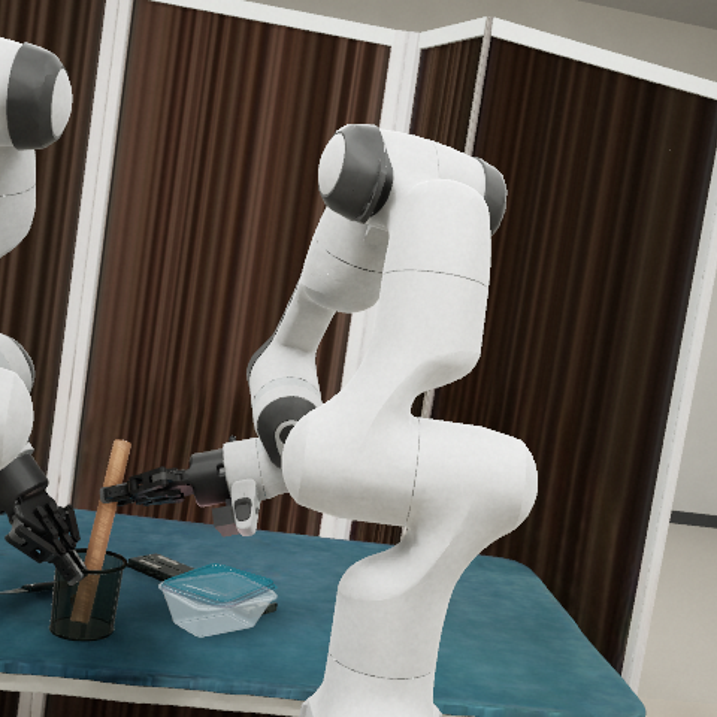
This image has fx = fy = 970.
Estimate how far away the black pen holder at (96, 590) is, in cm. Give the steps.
Actual size ≈ 8.2 cm
Edge pixels: (53, 590), (117, 600)
Apparent size = sqrt((117 - 53)^2 + (600 - 590)^2) = 65 px
Depth = focal length * actual size / apparent size = 970 * 8.2 / 65 = 122.4 cm
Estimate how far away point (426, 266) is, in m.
0.951
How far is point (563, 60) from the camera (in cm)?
203.1
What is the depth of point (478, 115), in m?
1.970
